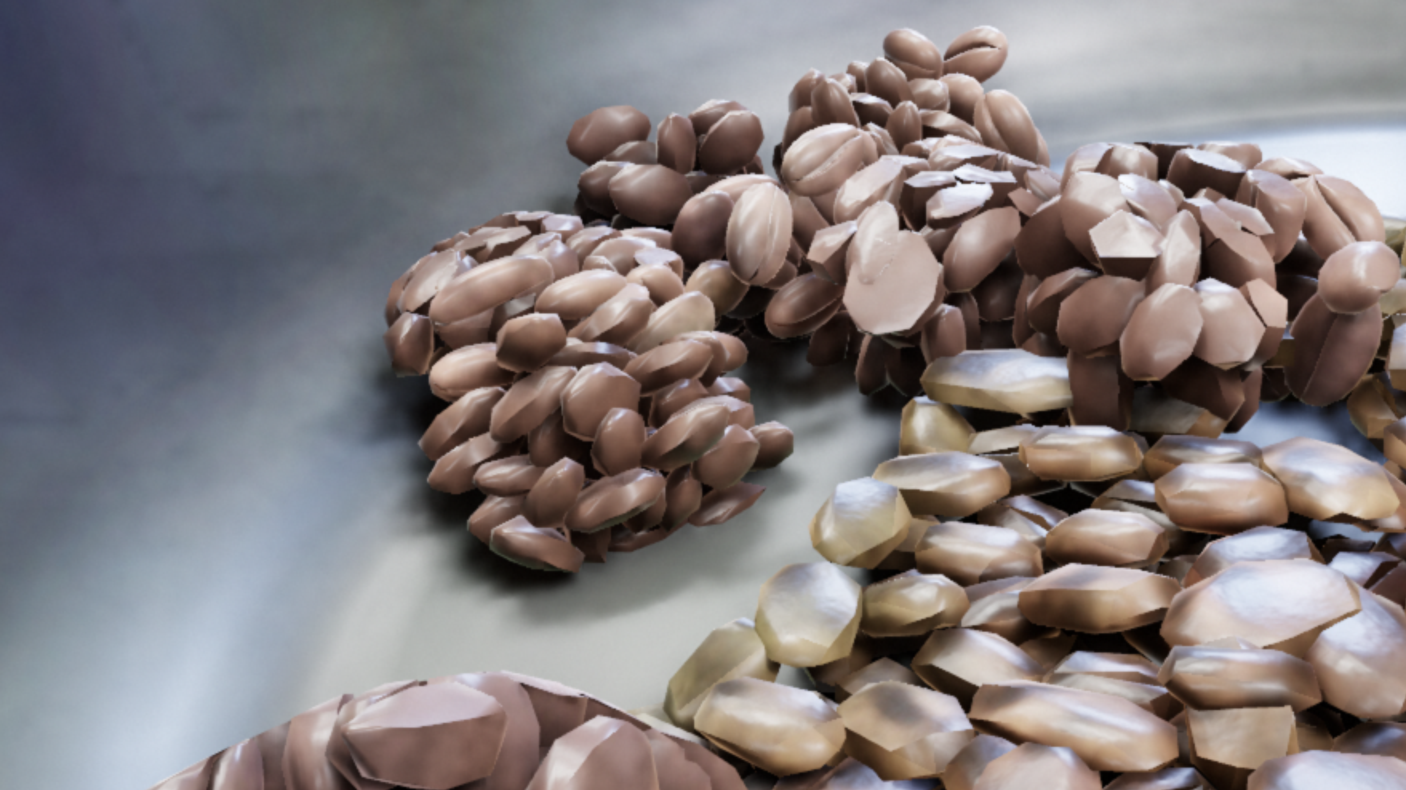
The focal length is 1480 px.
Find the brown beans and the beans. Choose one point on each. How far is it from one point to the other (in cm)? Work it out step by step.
Brown beans: at (616, 413), depth: about 13.1 cm
Beans: at (1077, 702), depth: about 9.8 cm
Gap in the image plane: about 3.7 cm
Depth gap = 13.1 - 9.8 = 3.3 cm
Distance = sqrt(gap in the image plane^2 + depth gap^2) = sqrt(3.7^2 + 3.3^2) = 5.0 cm
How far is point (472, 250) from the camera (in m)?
0.151
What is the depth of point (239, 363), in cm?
15.0
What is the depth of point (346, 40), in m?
0.170
